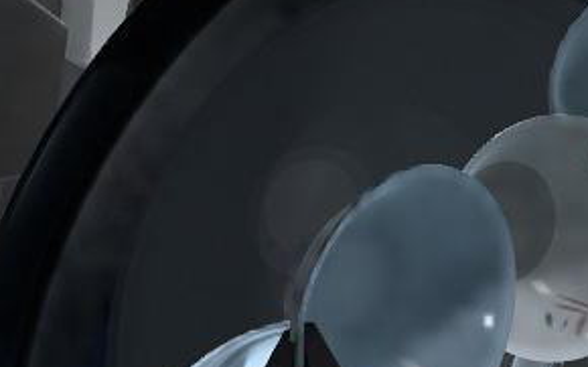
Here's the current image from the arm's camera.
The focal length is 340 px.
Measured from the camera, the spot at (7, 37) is 0.277 meters away.
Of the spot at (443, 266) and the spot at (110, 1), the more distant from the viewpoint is the spot at (110, 1).
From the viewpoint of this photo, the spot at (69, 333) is 0.155 meters away.
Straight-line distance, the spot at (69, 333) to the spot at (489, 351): 0.181 meters.
